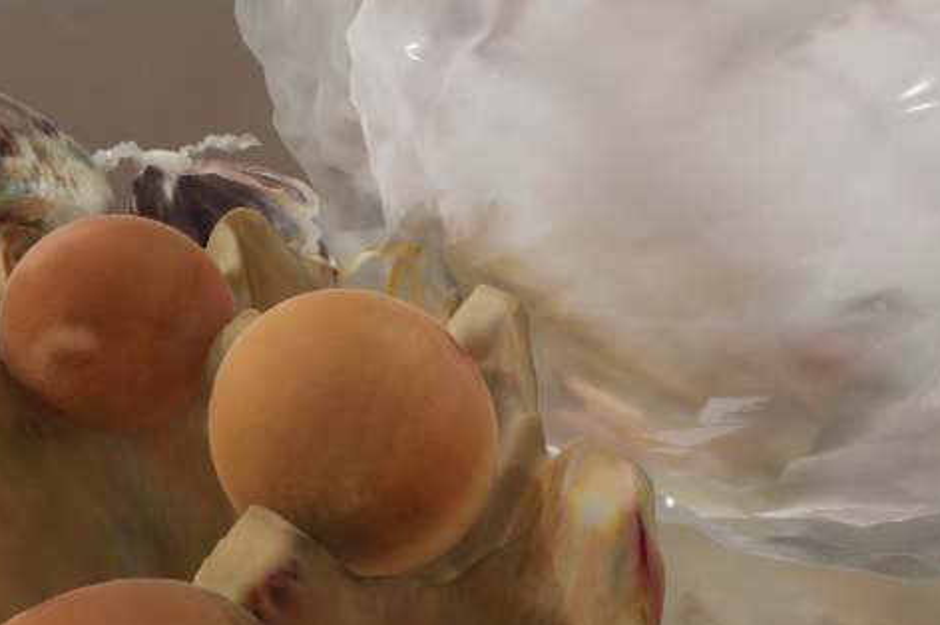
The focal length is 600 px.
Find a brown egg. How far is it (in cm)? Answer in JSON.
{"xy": [305, 377], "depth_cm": 7.5}
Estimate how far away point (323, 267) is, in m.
0.160
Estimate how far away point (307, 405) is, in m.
0.074
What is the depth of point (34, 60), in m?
1.499
